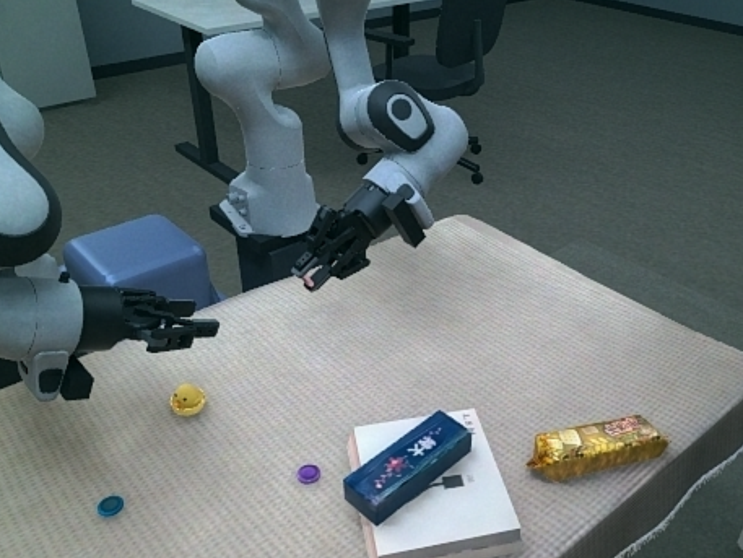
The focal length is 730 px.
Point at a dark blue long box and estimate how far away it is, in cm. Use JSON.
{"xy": [405, 472], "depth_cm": 85.3}
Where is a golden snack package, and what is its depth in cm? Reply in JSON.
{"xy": [566, 457], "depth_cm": 92.9}
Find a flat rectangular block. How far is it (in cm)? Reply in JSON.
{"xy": [467, 503], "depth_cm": 85.8}
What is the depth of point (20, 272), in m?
1.112
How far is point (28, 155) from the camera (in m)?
1.007
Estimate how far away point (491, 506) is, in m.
0.855
